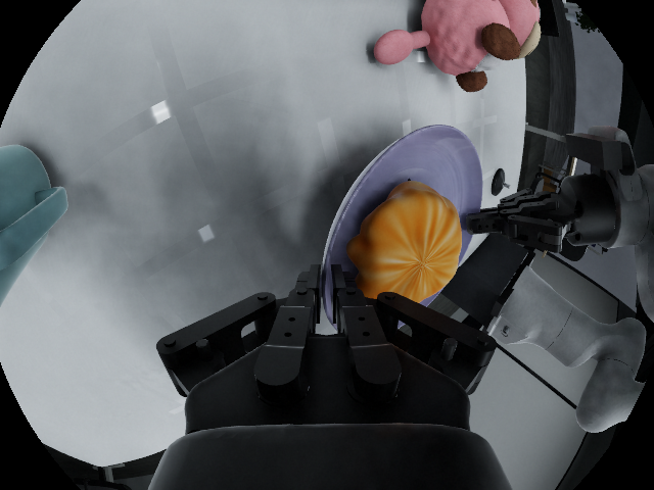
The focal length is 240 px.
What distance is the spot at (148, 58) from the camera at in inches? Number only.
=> 3.2
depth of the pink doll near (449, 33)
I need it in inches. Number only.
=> 4.7
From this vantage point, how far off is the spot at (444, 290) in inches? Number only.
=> 20.9
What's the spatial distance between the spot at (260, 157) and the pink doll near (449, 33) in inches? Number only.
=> 7.2
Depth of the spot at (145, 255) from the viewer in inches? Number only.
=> 5.3
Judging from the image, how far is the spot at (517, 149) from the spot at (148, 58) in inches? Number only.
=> 24.2
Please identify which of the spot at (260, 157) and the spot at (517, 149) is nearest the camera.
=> spot at (260, 157)
